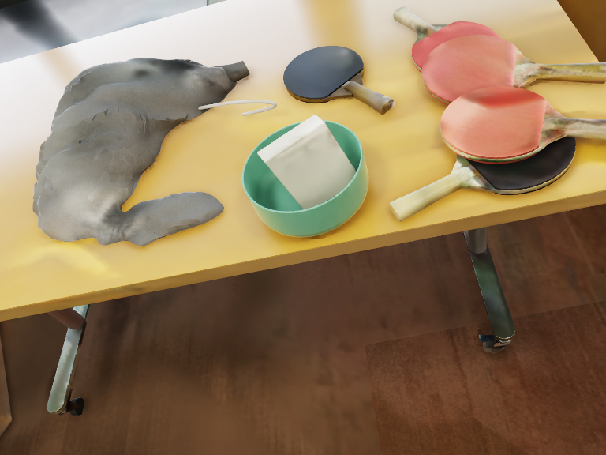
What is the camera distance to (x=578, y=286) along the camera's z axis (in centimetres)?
134.3

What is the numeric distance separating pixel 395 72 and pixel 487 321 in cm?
78.4

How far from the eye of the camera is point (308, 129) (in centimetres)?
66.7

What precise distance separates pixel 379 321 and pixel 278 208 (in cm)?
78.8

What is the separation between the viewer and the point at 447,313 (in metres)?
1.400

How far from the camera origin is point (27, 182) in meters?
0.973

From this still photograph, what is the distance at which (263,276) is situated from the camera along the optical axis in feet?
5.397

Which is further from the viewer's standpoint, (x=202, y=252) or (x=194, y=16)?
(x=194, y=16)

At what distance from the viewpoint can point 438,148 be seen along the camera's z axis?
747mm

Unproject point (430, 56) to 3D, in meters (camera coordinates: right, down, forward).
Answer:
(0.209, -0.279, 0.825)

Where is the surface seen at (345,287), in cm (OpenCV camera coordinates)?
(12.9, 18.1, 153.9)

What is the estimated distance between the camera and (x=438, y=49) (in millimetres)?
828

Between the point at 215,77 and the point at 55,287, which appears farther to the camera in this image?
the point at 215,77

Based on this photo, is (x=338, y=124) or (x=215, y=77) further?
(x=215, y=77)

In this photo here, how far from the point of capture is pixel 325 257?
28.30 inches

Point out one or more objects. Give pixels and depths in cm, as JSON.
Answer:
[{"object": "grey jacket", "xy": [117, 106], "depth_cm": 88.5}, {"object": "black paddle", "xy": [533, 173], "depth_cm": 65.7}, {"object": "dark blue paddle", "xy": [336, 67], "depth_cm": 90.9}, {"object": "red paddle", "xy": [512, 129], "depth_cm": 69.2}]

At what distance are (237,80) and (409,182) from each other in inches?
17.41

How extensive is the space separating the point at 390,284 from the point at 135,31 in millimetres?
957
